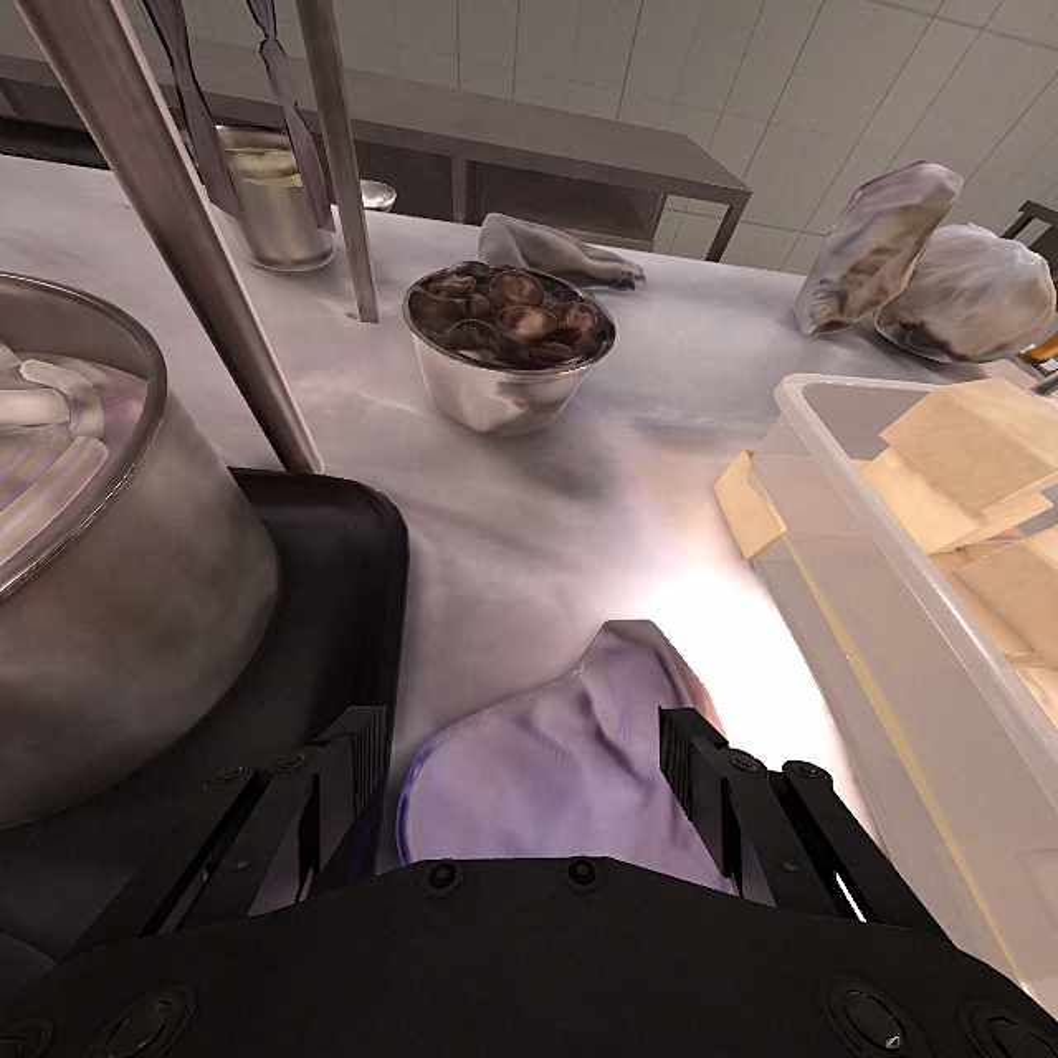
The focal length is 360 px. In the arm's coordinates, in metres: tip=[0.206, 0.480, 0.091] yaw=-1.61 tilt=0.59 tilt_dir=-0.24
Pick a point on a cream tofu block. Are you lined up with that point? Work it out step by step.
Cream tofu block: pixel (954, 435)
Going straight down, the gripper lands at: (496, 753)
Error right in the image: about 0.269 m
Error up in the image: about 0.165 m
Image right, in the arm's axes = (cos(yaw), sin(yaw)) = (cos(-1.61), sin(-1.61)) = (-0.039, -0.999)
Image up, in the arm's axes = (-sin(yaw), cos(yaw)) = (0.999, -0.039)
Move = error right * image right + error up * image up = 0.269 * (-0.039, -0.999) + 0.165 * (0.999, -0.039) = (0.154, -0.275) m
New position = tip + move = (0.206, 0.480) + (0.154, -0.275) = (0.360, 0.205) m
Distance to move = sqrt(0.154^2 + (-0.275)^2) = 0.315 m
Lined up (within 0.02 m)? 0.315 >= 0.02, so no
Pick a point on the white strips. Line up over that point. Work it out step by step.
White strips: pixel (71, 462)
Going straight down, the gripper lands at: (496, 753)
Error right in the image: about -0.150 m
Error up in the image: about 0.074 m
Image right, in the arm's axes = (cos(yaw), sin(yaw)) = (cos(-1.61), sin(-1.61)) = (-0.039, -0.999)
Image up, in the arm's axes = (-sin(yaw), cos(yaw)) = (0.999, -0.039)
Move = error right * image right + error up * image up = -0.150 * (-0.039, -0.999) + 0.074 * (0.999, -0.039) = (0.080, 0.147) m
New position = tip + move = (0.206, 0.480) + (0.080, 0.147) = (0.286, 0.627) m
Distance to move = sqrt(0.080^2 + 0.147^2) = 0.167 m
Lined up to begin with (within 0.02 m)? 0.167 >= 0.02, so no
